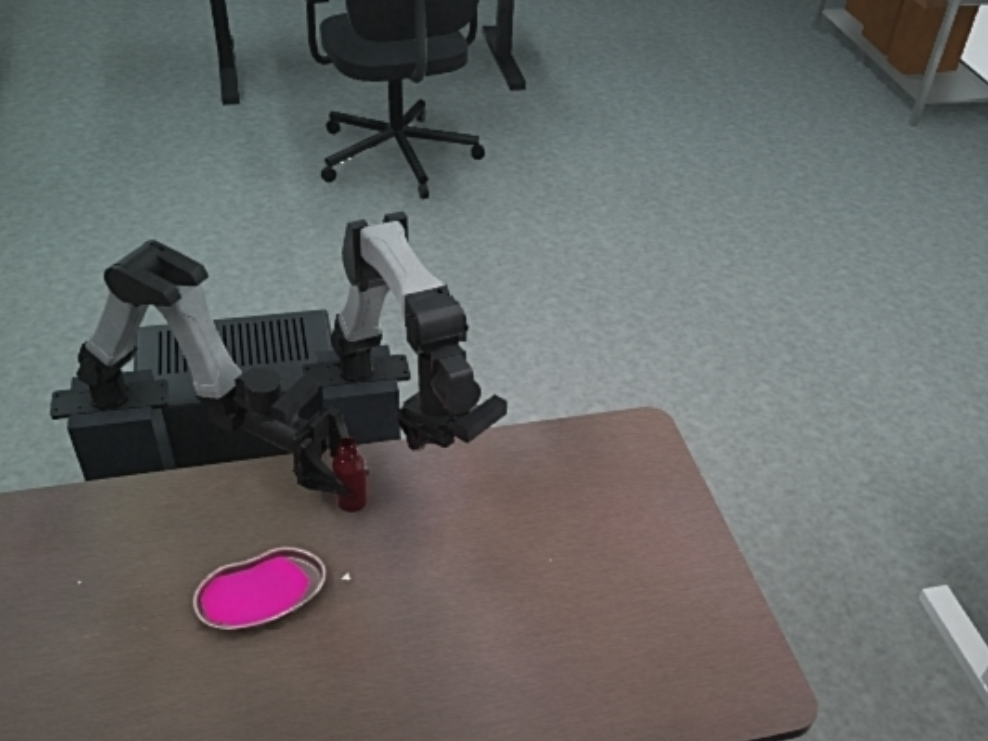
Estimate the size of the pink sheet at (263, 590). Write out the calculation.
Actual size ≈ 15.7 cm
Opposite edges: (204, 610), (306, 577)
Size in the image = √((306 − 204)² + (610 − 577)²) = 107 px
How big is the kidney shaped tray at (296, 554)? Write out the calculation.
Actual size ≈ 20.1 cm
Opposite edges: (195, 611), (324, 568)
Size in the image = √((324 − 195)² + (611 − 568)²) = 136 px
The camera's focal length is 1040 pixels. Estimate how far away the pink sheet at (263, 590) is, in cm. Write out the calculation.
Distance from the camera = focal length × actual size ÷ size in the image = 1040 × 15.7 ÷ 107 = 152.6 cm
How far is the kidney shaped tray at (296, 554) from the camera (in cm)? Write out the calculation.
Distance from the camera = focal length × actual size ÷ size in the image = 1040 × 20.1 ÷ 136 = 153.7 cm
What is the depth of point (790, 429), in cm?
305.4
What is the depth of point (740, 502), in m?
2.829
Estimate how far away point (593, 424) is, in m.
1.923
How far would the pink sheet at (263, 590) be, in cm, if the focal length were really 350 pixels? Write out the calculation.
Distance from the camera = focal length × actual size ÷ size in the image = 350 × 15.7 ÷ 107 = 51.4 cm
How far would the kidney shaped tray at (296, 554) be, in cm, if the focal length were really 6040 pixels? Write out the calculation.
Distance from the camera = focal length × actual size ÷ size in the image = 6040 × 20.1 ÷ 136 = 892.7 cm
